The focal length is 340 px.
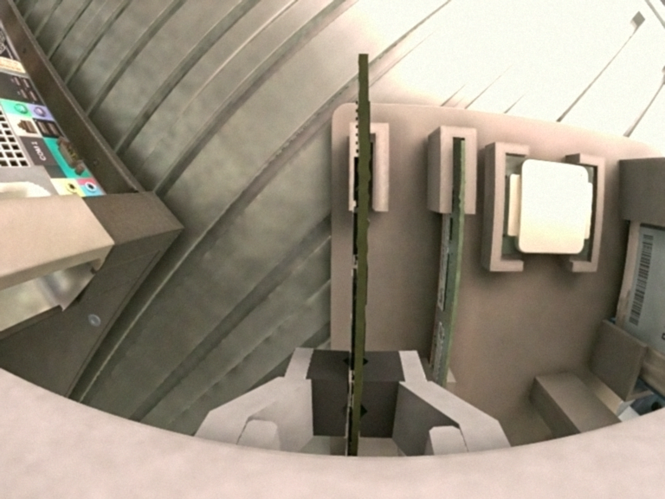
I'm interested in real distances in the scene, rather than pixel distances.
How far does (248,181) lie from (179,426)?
0.17 meters

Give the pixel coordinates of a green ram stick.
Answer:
(438,370)

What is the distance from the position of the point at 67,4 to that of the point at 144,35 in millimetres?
103

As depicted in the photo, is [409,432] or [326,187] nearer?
[409,432]

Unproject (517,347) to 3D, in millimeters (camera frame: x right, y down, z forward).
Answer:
(102, 54, 160)

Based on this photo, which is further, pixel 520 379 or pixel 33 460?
pixel 520 379

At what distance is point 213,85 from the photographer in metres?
0.16

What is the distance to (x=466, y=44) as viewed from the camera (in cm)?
14.2

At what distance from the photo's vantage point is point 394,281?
0.16 metres

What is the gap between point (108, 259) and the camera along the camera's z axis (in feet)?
0.38

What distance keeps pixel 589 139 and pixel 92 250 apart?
234 mm

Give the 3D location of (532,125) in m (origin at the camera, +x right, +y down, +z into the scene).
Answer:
(0.100, -0.062, 0.140)

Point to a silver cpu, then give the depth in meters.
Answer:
[561, 219], 0.132 meters

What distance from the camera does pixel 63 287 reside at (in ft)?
0.36

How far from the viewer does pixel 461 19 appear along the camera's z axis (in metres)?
0.14

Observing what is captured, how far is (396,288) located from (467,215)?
0.161 feet

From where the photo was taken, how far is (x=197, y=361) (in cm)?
19.9

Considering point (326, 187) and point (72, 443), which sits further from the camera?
point (326, 187)

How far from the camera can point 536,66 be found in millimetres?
140
